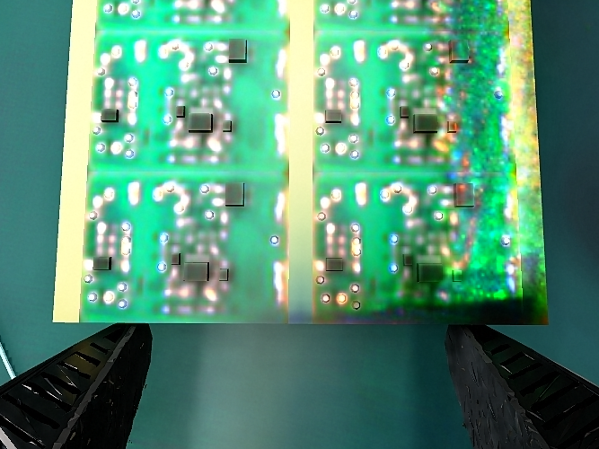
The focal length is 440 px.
| more distant of the surface at (22, 273) / the surface at (62, 426) | the surface at (22, 273) |
| more distant of the surface at (47, 88) / the surface at (495, 181) | the surface at (47, 88) |
| lens-to-surface at (177, 26) distance | 9.3 cm |
| measured depth of the surface at (135, 308) | 8.7 cm |
| the surface at (193, 135) camera depth | 9.1 cm |
| direct distance the surface at (177, 26)–the surface at (62, 426) | 7.8 cm |
| line length the surface at (193, 135) to the surface at (47, 88) | 9.0 cm |
